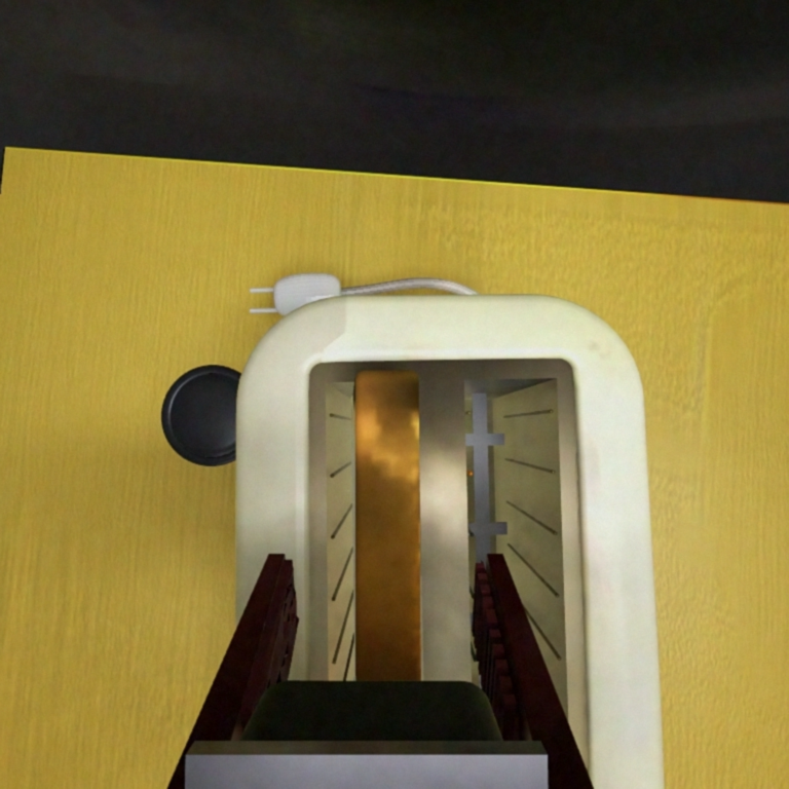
In a straight line, how far is the bread slice @ (x=380, y=576) from the fingertips?
8 millimetres

How far must the end effector move forward until its tips are level with the surface at (x=410, y=297)?
A: 133 millimetres B: 31 millimetres C: 64 millimetres D: 274 millimetres
C: 64 millimetres

Should the hand be moved left or right to match up with the surface at (x=313, y=522)?
A: right B: left
B: left

The surface at (x=424, y=523): nearer than 24 millimetres to the end effector's fingertips?
A: Yes B: No
B: No

Vertical misalignment, gripper frame, to the surface at (x=410, y=297): how much and which way?
A: down 60 millimetres B: up 60 millimetres
B: up 60 millimetres

Teleop check — nudging the hand 70 millimetres forward, would it still be short of the surface at (x=313, y=522)?
A: Yes B: No
B: No

Find the left/right offset of the surface at (x=410, y=297) relative to the tips of the gripper.
right 7 millimetres

